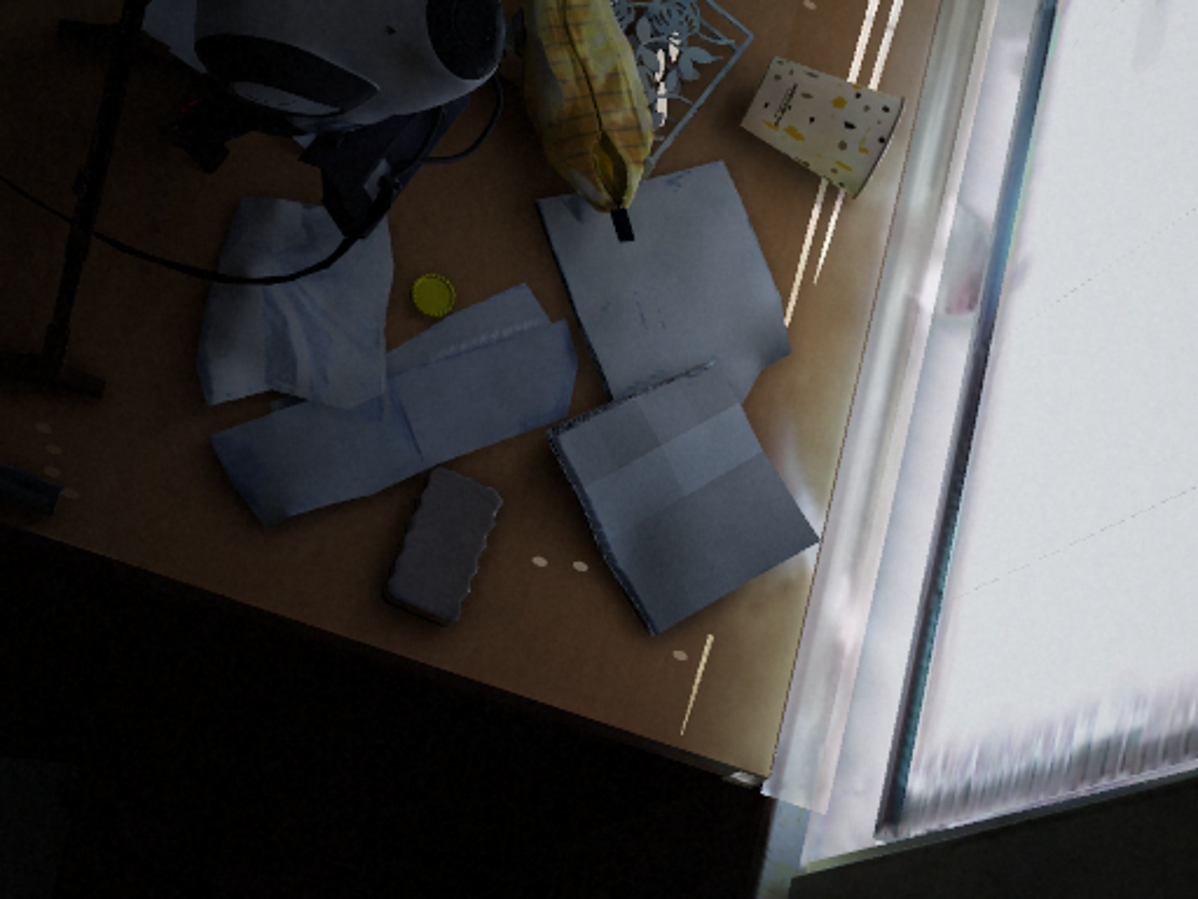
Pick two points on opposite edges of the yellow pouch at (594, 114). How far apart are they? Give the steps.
Physical size ≈ 8.7 cm
Opposite edges: (538, 131), (647, 100)
Size in the image = √((647 − 538)² + (131 − 100)²) = 113 px
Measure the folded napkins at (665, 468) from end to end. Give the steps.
Physical size ≈ 16.4 cm
Opposite edges: (624, 396), (734, 589)
Size in the image = √((734 − 624)² + (589 − 396)²) = 222 px
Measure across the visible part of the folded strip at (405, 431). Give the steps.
Physical size ≈ 7.5 cm
Opposite edges: (386, 377), (419, 472)
Size in the image = √((419 − 386)² + (472 − 377)²) = 101 px
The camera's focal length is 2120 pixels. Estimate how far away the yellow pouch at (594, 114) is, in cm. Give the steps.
Depth = focal length × physical size ÷ size in the image = 2120 × 8.7 ÷ 113 = 163.2 cm
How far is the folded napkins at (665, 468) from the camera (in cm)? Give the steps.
Depth = focal length × physical size ÷ size in the image = 2120 × 16.4 ÷ 222 = 156.6 cm
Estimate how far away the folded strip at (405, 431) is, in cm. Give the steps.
Depth = focal length × physical size ÷ size in the image = 2120 × 7.5 ÷ 101 = 157.4 cm
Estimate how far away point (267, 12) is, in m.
1.221
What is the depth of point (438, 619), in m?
1.483
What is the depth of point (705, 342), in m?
1.622
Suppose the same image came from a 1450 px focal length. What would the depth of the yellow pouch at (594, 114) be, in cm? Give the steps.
Depth = focal length × physical size ÷ size in the image = 1450 × 8.7 ÷ 113 = 111.6 cm
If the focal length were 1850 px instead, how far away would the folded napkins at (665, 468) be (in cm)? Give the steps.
Depth = focal length × physical size ÷ size in the image = 1850 × 16.4 ÷ 222 = 136.7 cm
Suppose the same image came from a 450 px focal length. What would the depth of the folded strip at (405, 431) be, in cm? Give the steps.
Depth = focal length × physical size ÷ size in the image = 450 × 7.5 ÷ 101 = 33.4 cm
